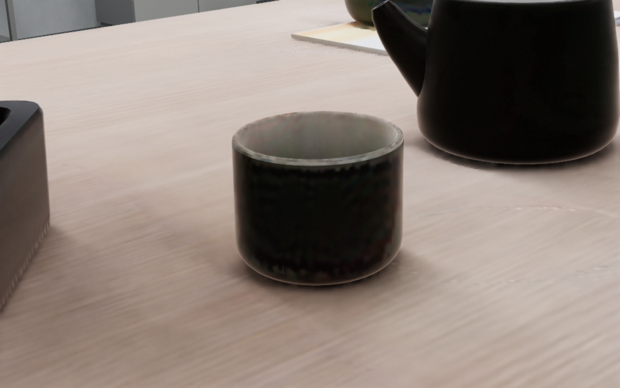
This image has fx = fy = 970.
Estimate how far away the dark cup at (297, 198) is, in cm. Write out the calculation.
Physical size ≈ 5.5 cm
Edge pixels: (233, 198), (403, 198)
Size in the image = 403 − 233 = 170 px
Depth = focal length × physical size ÷ size in the image = 970 × 5.5 ÷ 170 = 31.4 cm
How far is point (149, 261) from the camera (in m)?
0.337
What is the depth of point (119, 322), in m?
0.295
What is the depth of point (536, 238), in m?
0.347
